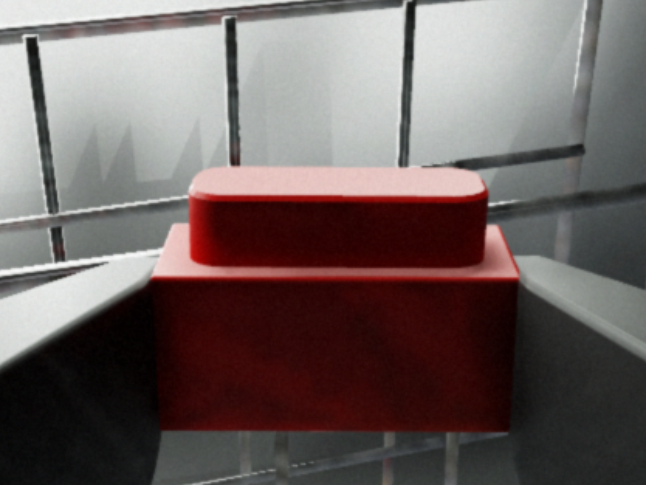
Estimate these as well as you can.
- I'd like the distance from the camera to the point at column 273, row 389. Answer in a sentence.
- Along the camera's viewing axis, the point at column 273, row 389 is 10.0 cm out.
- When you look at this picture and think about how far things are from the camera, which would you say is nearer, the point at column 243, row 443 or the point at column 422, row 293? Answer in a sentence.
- Weighing the point at column 243, row 443 against the point at column 422, row 293 for camera distance, the nearer is the point at column 422, row 293.
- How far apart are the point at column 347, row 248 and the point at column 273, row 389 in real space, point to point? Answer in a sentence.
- From the point at column 347, row 248 to the point at column 273, row 389 it is 1.4 cm.
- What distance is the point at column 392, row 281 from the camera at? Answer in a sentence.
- The picture puts the point at column 392, row 281 at a depth of 9.6 cm.
